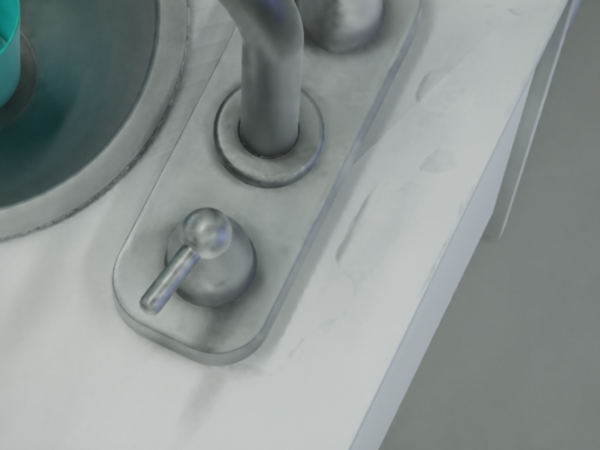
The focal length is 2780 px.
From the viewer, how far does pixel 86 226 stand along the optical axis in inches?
37.76

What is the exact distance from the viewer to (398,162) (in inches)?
38.05

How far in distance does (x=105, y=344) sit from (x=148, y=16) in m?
0.12

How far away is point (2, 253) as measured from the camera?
0.96 m

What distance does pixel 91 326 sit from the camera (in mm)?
950

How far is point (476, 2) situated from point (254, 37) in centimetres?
16.6

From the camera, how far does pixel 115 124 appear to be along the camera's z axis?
3.267 ft

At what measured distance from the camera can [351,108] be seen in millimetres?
955

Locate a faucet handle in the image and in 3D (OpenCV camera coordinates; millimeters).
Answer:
(218, 268), at (-27, 14, 909)

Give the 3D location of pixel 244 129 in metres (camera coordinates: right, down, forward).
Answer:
(-0.019, -0.032, 0.930)

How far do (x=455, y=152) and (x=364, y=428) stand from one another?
7.82 inches

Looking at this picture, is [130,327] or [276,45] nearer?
[276,45]

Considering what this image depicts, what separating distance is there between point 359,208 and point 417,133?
0.03 m

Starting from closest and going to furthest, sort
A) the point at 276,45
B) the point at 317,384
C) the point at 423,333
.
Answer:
the point at 276,45 < the point at 317,384 < the point at 423,333

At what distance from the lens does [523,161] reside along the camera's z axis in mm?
1284

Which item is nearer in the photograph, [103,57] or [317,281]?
[317,281]

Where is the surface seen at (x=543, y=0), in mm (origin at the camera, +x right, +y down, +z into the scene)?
(86, -79, 983)

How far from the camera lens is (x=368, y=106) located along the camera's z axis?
0.95 m

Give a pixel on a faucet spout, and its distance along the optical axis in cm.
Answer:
(275, 118), 90.3 cm
